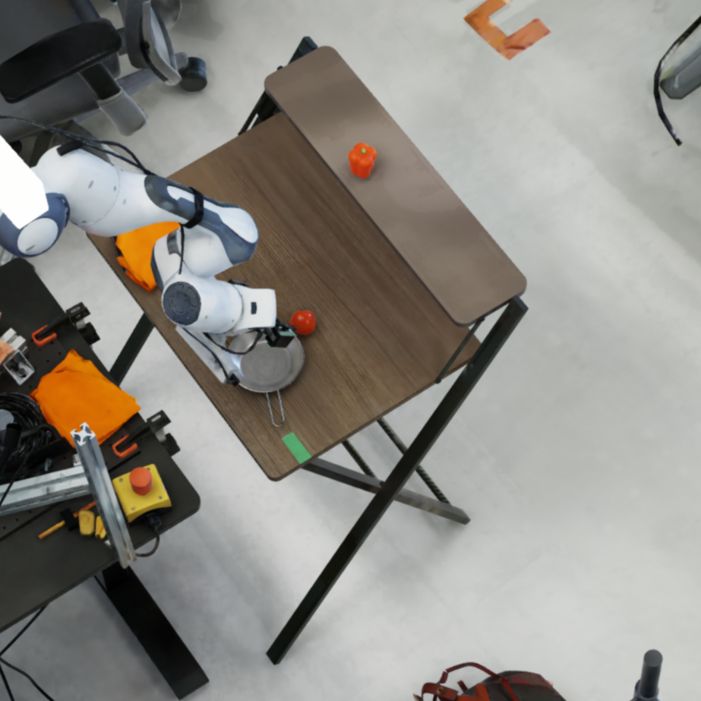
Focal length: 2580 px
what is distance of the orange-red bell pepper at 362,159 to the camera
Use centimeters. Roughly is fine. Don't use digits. Four hundred fifty-three centimetres.
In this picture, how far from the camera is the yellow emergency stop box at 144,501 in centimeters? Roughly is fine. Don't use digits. Four hundred thirty-two centimetres.
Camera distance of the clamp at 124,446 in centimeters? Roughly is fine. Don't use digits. Four hundred forty-one centimetres.
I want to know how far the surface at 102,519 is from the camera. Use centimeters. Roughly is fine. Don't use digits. Four hundred seventeen centimetres.
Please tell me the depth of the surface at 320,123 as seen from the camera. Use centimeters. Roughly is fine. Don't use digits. Four hundred sixty-three centimetres.
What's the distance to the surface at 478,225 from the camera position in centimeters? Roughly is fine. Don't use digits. Four hundred fifty-two centimetres.
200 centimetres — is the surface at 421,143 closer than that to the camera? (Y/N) N.
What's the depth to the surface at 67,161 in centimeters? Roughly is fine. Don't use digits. Three hundred ninety-seven centimetres.
